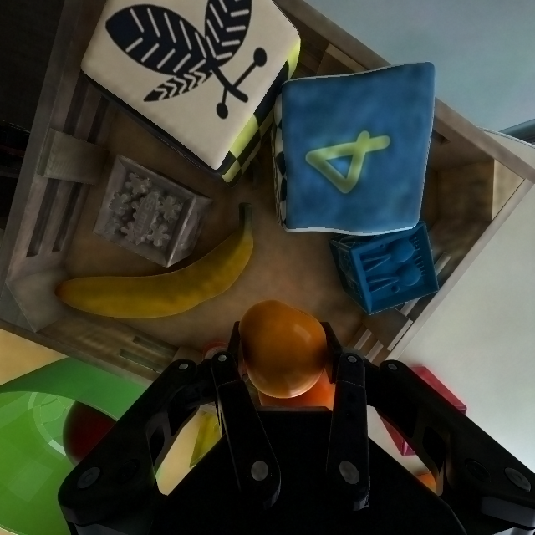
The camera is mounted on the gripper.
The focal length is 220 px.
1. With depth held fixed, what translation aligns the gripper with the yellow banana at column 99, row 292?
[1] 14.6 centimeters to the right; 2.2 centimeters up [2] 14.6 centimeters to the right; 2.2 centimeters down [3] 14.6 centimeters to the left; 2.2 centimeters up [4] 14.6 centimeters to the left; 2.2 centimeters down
[3] 14.6 centimeters to the left; 2.2 centimeters up
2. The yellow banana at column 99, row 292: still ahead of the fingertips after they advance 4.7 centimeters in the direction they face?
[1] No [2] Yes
[1] No
